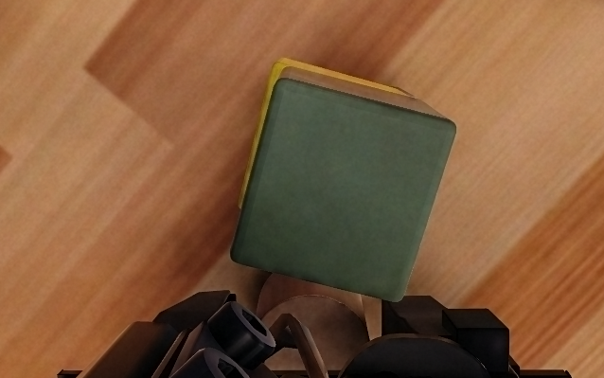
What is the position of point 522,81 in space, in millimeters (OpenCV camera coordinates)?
(57, -28, 179)

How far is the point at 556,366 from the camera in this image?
0.196 meters

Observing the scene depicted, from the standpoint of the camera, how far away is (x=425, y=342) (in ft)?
0.392

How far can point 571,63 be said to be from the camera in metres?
0.178

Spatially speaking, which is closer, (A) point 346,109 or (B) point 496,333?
(A) point 346,109

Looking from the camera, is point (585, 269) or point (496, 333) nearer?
point (496, 333)

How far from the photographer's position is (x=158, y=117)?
0.598 ft

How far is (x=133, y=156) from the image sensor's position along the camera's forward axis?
0.184 meters

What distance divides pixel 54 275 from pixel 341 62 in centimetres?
9.6

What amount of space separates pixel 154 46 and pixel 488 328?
0.354 ft

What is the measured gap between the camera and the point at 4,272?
0.629 ft

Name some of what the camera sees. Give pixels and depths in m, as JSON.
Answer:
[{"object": "green block", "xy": [369, 159], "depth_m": 0.098}]

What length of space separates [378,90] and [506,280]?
0.094m

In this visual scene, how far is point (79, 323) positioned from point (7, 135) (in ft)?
0.179

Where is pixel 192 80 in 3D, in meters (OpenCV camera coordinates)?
(-0.028, -0.028, 0.180)

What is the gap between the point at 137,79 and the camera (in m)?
0.180

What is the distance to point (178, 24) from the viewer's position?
17.7 cm

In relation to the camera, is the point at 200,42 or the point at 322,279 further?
the point at 200,42
